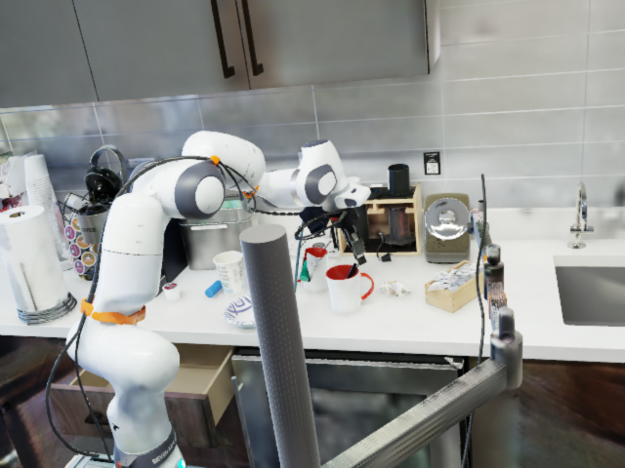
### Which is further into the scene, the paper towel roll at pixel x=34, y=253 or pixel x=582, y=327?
The paper towel roll at pixel x=34, y=253

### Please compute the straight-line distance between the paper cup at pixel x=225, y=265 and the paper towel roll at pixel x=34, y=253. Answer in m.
0.54 metres

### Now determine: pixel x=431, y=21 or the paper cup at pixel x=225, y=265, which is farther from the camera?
The paper cup at pixel x=225, y=265

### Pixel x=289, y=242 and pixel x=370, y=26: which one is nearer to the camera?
Pixel x=370, y=26

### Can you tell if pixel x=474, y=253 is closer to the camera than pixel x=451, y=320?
No

